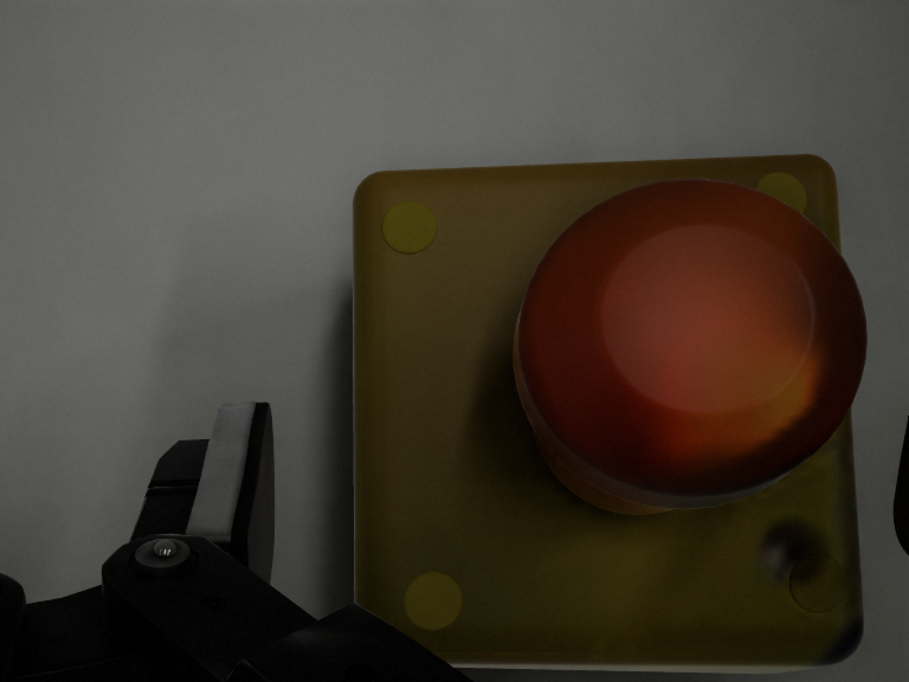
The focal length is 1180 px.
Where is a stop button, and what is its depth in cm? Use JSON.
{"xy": [532, 385], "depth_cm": 13.6}
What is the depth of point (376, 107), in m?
0.23
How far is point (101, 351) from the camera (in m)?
0.22
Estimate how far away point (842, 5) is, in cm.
23.2
